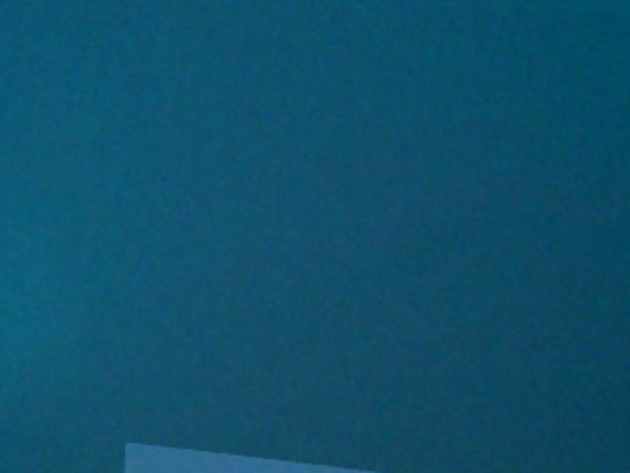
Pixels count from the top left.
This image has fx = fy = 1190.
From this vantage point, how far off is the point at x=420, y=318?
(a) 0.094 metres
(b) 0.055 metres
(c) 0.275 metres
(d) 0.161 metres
(d)
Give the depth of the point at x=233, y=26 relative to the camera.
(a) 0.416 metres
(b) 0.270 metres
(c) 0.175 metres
(c)
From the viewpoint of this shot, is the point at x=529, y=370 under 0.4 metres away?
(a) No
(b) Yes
(b)
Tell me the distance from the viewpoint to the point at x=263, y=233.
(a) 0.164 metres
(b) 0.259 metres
(a)
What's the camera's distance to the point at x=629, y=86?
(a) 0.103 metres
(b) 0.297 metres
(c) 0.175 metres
(c)
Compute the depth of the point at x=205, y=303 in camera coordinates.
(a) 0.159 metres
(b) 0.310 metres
(a)
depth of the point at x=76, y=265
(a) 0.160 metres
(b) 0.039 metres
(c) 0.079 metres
(a)
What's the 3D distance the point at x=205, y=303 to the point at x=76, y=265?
0.019 metres.
